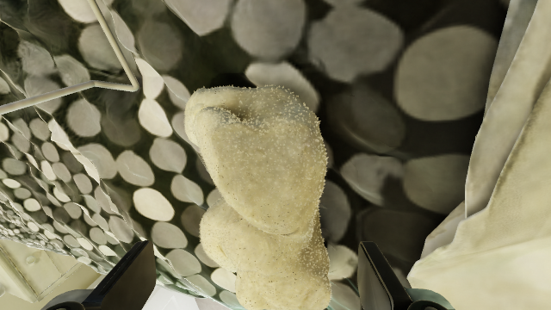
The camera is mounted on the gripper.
- Move the jaws to point at the beige plush toy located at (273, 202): how far each way?
- Right by 0.007 m, up by 0.008 m.
- Camera-to-white wire rack located at (25, 103) range?
- 0.226 m.
- Compared with the jaws, is the white wire rack located at (25, 103) on the left or the right?
- Left.
- how far forward must the claw go to be level with the beige plush toy
- 0.032 m.
- Would the jaws have to travel up or down in the wrist-cam image to be aimed directly at the white wire rack located at (25, 103)?
- Up.
- on the wrist cam picture how far up or down is point (179, 134) from where the fingers aim
- Up by 0.029 m.
- Right or left: which way to slide the gripper toward point (66, 110)?
- Left.
